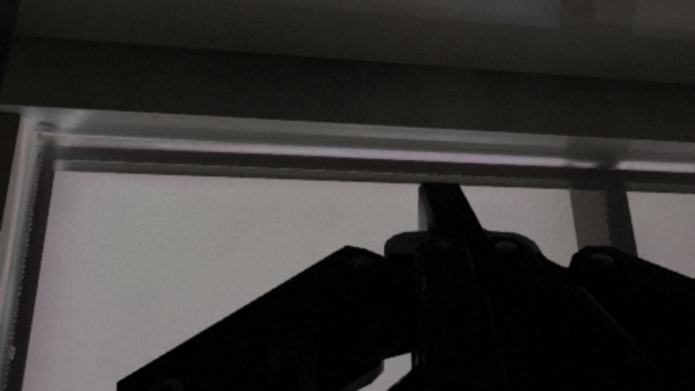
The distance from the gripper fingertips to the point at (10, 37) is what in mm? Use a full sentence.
The straight-line distance between the gripper tips and the point at (10, 37) is 340 mm.
